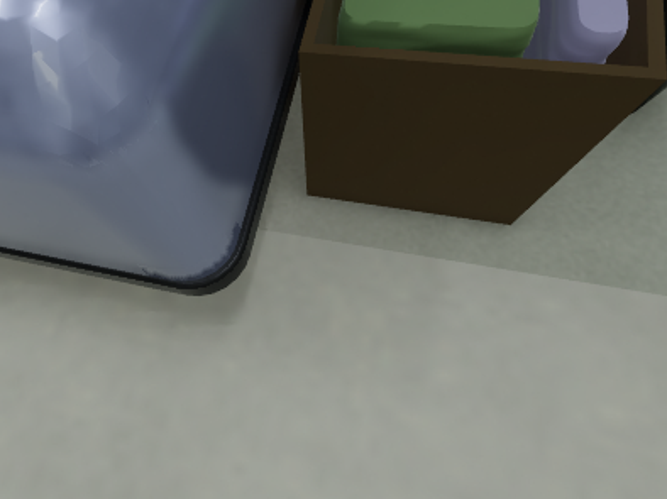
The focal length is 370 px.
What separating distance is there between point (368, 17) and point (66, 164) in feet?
0.907

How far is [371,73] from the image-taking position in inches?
13.35

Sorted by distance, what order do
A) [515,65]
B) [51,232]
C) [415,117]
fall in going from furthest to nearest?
[415,117] → [515,65] → [51,232]

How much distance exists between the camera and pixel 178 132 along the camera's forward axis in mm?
186

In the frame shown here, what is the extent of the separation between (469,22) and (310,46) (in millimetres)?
128

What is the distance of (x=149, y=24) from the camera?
0.163 m

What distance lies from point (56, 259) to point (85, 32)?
0.254 meters

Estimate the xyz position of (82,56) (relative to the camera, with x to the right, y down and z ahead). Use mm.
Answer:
(-104, -80, 138)

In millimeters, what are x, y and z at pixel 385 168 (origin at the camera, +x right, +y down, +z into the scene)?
(52, -99, 462)

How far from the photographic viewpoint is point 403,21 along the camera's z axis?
326 mm

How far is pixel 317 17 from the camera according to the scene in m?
0.341

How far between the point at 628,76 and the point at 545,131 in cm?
6.7

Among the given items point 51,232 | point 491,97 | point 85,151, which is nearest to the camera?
point 85,151

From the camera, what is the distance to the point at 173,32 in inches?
6.90

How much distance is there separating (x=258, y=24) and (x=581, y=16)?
0.251 m

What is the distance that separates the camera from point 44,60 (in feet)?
0.432

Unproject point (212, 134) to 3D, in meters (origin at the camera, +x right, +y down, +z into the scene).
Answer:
(-0.081, -0.075, 0.231)

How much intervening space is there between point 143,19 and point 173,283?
0.207 metres

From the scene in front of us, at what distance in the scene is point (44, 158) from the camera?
150mm

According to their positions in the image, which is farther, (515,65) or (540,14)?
(540,14)

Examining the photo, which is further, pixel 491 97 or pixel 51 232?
pixel 491 97

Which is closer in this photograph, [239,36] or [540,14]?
[239,36]

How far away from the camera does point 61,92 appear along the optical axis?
138 millimetres
